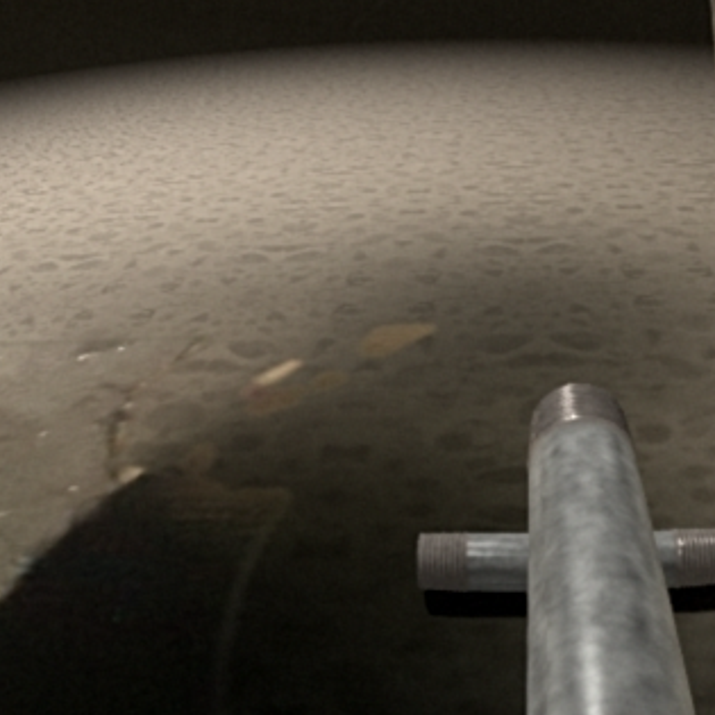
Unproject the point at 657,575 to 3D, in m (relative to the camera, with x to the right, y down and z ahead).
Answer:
(0.038, 0.030, 0.093)

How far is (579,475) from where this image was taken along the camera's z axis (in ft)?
0.370

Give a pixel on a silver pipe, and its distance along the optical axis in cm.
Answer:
(443, 559), 24.1 cm

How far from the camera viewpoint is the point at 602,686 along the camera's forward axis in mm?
73

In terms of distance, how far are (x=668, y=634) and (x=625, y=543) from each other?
0.016m

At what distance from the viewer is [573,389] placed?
0.462 ft

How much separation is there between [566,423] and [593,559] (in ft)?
0.129

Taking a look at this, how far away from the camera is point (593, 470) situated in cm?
11.3

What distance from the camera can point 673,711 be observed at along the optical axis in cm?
7.0

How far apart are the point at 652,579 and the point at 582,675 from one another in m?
0.021

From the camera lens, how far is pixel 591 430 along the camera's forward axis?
125 mm

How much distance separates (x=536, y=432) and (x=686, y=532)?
0.127 metres

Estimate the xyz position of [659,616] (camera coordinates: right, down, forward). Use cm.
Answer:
(3.5, 3.2, 8.5)

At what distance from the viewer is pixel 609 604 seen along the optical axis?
85 mm

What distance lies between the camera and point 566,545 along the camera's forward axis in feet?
0.324
